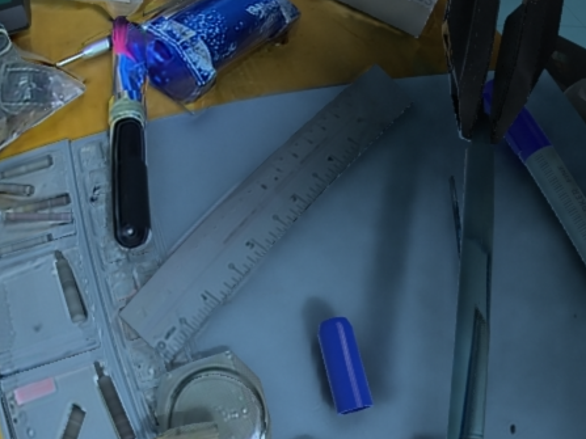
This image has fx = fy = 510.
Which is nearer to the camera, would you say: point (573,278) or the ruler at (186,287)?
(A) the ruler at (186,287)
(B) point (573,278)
(A) the ruler at (186,287)
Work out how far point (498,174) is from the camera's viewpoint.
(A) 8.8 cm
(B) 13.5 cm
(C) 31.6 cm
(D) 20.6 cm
(D) 20.6 cm
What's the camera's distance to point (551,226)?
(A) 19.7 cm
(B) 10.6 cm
(A) 19.7 cm
